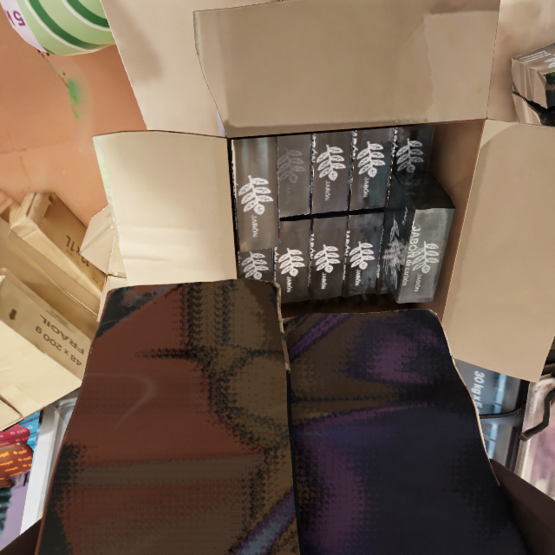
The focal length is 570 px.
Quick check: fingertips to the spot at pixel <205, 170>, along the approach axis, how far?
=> 32.2 centimetres
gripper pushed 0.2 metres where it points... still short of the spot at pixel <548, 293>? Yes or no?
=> yes
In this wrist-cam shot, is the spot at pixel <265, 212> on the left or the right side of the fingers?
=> left
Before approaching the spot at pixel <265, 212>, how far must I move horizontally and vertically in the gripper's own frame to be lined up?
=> left: 1.0 centimetres, down: 5.4 centimetres
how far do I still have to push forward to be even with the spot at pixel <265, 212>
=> 34.8 centimetres
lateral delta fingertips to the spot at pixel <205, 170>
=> left: 5.3 centimetres
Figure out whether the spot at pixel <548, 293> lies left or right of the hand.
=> right
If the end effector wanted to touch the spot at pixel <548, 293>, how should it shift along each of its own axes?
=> right: 22.1 centimetres, down: 12.1 centimetres, forward: 34.1 centimetres
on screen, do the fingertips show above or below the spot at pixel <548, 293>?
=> below
